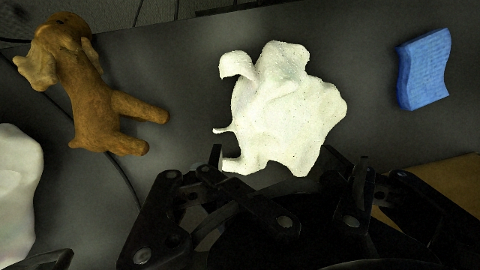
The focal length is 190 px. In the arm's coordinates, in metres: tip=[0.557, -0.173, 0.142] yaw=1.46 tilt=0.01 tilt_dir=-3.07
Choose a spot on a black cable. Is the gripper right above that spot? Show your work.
Black cable: at (3, 57)
Going straight down, the gripper lands at: (257, 119)
Gap right in the image: about -0.375 m
Gap up in the image: about 0.077 m
Image right, in the arm's axes = (cos(yaw), sin(yaw)) = (cos(1.46), sin(1.46)) = (0.111, 0.994)
Image up, in the arm's axes = (-sin(yaw), cos(yaw)) = (-0.994, 0.111)
Move = gap right * image right + gap up * image up = -0.375 * (0.111, 0.994) + 0.077 * (-0.994, 0.111) = (-0.118, -0.364) m
New position = tip + move = (0.557, -0.173) + (-0.118, -0.364) = (0.439, -0.537) m
Length of the move = sqrt((-0.118)^2 + (-0.364)^2) = 0.383 m
Lined up (within 0.02 m)? 0.383 >= 0.02, so no
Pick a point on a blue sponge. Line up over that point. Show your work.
Blue sponge: at (426, 66)
Going straight down, the gripper lands at: (257, 119)
Gap right in the image: about 0.271 m
Gap up in the image: about 0.073 m
Image right, in the arm's axes = (cos(yaw), sin(yaw)) = (cos(1.46), sin(1.46)) = (0.111, 0.994)
Image up, in the arm's axes = (-sin(yaw), cos(yaw)) = (-0.994, 0.111)
Move = gap right * image right + gap up * image up = 0.271 * (0.111, 0.994) + 0.073 * (-0.994, 0.111) = (-0.042, 0.277) m
New position = tip + move = (0.557, -0.173) + (-0.042, 0.277) = (0.515, 0.104) m
Length of the move = sqrt((-0.042)^2 + 0.277^2) = 0.280 m
Lined up before moving (within 0.02 m)? 0.280 >= 0.02, so no
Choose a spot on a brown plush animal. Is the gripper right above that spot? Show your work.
Brown plush animal: at (60, 34)
Going straight down, the gripper lands at: (257, 119)
Gap right in the image: about -0.242 m
Gap up in the image: about 0.102 m
Image right, in the arm's axes = (cos(yaw), sin(yaw)) = (cos(1.46), sin(1.46)) = (0.111, 0.994)
Image up, in the arm's axes = (-sin(yaw), cos(yaw)) = (-0.994, 0.111)
Move = gap right * image right + gap up * image up = -0.242 * (0.111, 0.994) + 0.102 * (-0.994, 0.111) = (-0.128, -0.229) m
New position = tip + move = (0.557, -0.173) + (-0.128, -0.229) = (0.429, -0.402) m
Length of the move = sqrt((-0.128)^2 + (-0.229)^2) = 0.262 m
Lined up (within 0.02 m)? 0.262 >= 0.02, so no
